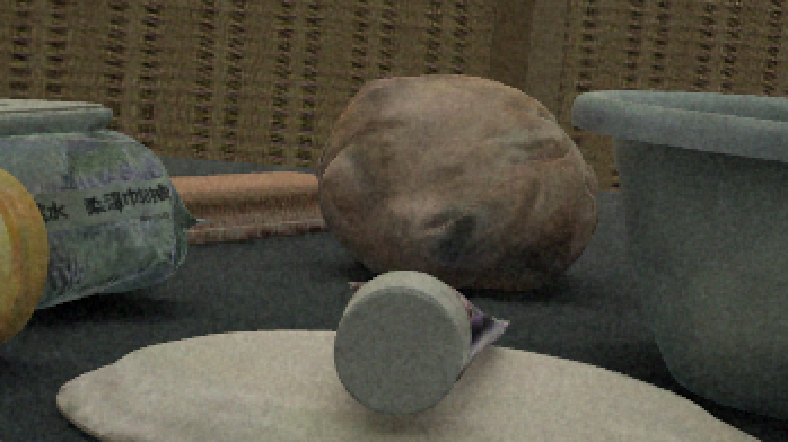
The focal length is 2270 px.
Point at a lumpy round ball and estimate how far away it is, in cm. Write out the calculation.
Location: (468, 186)
Opposite edges: (316, 175), (598, 187)
Apparent size = sqrt((598 - 316)^2 + (187 - 175)^2) = 282 px
Physical size: about 12.5 cm
Distance = focal length * physical size / apparent size = 2270 * 12.5 / 282 = 100.6 cm
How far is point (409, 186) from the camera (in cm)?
95.8
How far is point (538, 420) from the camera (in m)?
0.60
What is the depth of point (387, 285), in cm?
57.7
